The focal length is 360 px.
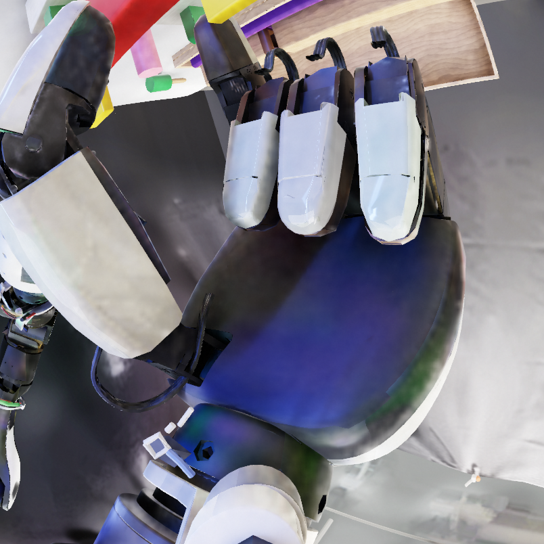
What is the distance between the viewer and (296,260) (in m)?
0.116

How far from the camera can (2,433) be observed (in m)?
0.346

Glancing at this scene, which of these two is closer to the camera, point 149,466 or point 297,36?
point 149,466

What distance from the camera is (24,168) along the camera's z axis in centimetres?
6.3

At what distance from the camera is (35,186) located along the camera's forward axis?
0.062 m

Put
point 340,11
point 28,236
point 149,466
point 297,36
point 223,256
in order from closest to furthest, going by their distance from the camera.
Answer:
point 28,236 < point 149,466 < point 223,256 < point 340,11 < point 297,36

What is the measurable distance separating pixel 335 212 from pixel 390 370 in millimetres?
39

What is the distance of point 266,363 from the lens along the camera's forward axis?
93mm

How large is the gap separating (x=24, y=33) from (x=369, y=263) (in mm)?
230

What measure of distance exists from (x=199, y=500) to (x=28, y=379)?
42.9 cm

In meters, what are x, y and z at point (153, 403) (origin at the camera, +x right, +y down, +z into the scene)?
(-0.034, 0.038, 0.096)

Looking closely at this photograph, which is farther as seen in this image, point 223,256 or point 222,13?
point 223,256

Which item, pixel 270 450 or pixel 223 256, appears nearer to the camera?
pixel 270 450

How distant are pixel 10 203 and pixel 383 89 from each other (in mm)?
89

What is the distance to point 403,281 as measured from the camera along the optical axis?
8.9 cm

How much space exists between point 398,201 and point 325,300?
0.125 ft

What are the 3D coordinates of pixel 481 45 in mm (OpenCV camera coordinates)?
(183, -197, 233)

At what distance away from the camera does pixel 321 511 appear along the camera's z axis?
0.262 feet

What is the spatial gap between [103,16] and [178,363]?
0.343 ft

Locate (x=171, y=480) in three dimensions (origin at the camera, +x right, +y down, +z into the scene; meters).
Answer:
(-0.023, 0.049, 0.072)

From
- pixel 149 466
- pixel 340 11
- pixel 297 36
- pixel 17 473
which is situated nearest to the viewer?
pixel 149 466

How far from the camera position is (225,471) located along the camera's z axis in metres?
0.074

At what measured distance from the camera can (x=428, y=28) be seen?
0.252m
